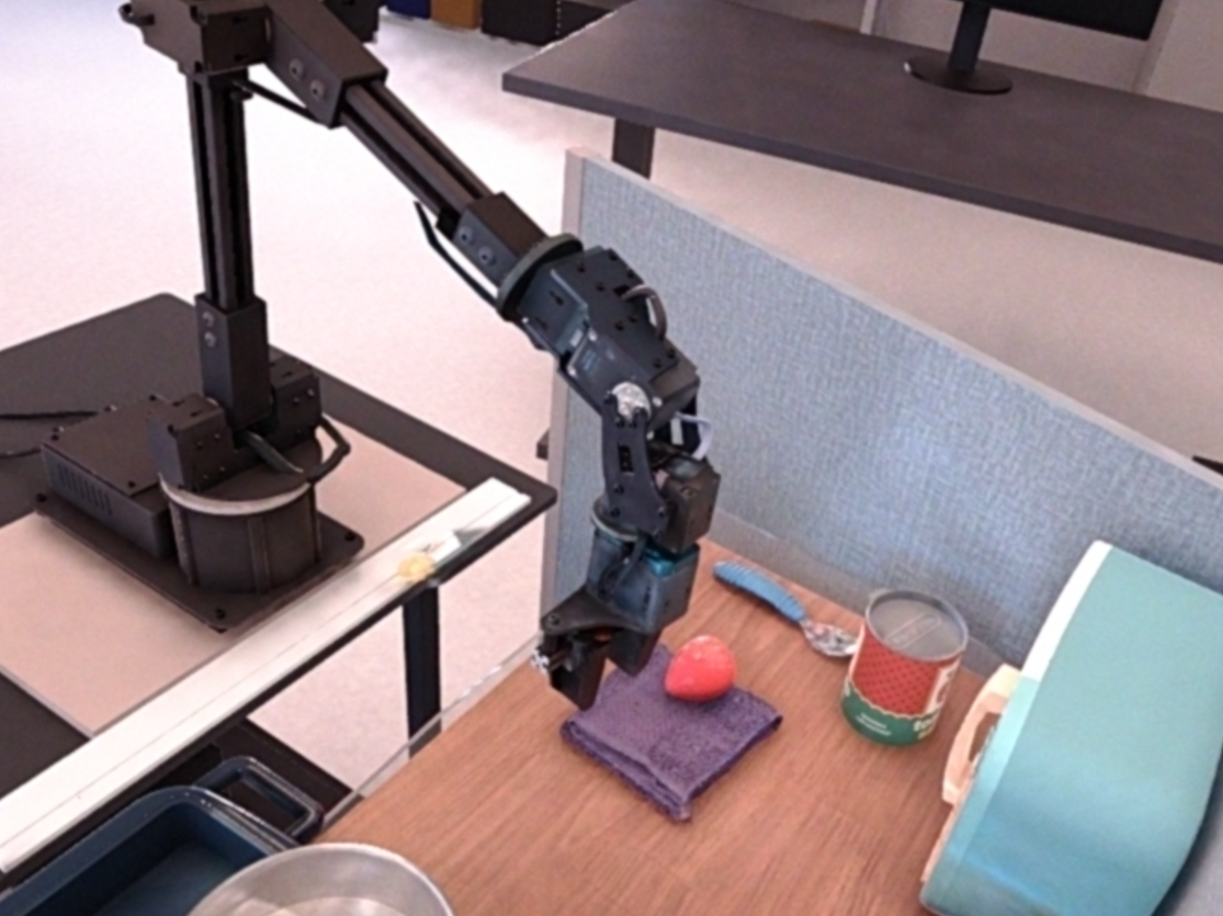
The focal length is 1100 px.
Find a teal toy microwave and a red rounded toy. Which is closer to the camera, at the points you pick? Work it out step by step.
Teal toy microwave: at (1013, 860), depth ≈ 55.0 cm
Red rounded toy: at (708, 659), depth ≈ 68.9 cm
Comparison: 55.0 < 68.9
Answer: teal toy microwave
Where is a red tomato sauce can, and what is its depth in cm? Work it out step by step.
Position in the image: (904, 667)
Edge pixels: (882, 744), (926, 592)
Apparent size = sqrt((926 - 882)^2 + (744 - 592)^2) = 158 px
Actual size ≈ 10.4 cm
Distance = focal length * actual size / apparent size = 1100 * 10.4 / 158 = 72.4 cm
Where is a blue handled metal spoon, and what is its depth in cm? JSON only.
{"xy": [817, 632], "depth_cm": 79.5}
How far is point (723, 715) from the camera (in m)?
0.699
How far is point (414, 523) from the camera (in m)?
0.828
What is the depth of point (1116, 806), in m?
0.517
